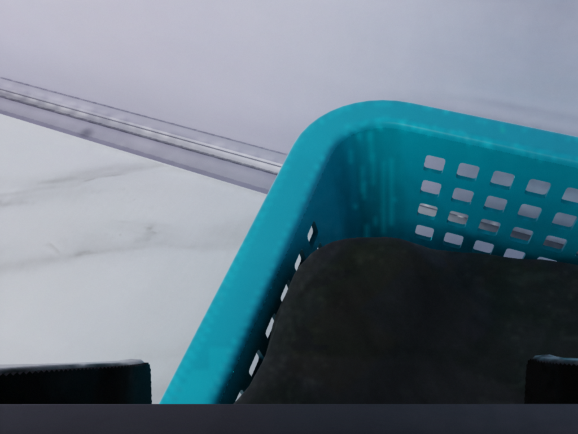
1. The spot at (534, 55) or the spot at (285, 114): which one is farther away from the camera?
The spot at (285, 114)
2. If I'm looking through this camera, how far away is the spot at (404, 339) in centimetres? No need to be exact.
Approximately 15 cm
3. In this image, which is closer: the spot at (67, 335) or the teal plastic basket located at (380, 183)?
The teal plastic basket located at (380, 183)
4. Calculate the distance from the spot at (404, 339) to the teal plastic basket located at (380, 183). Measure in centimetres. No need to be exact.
Approximately 9 cm
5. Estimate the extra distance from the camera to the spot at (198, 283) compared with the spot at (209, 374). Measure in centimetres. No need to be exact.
Approximately 14 cm
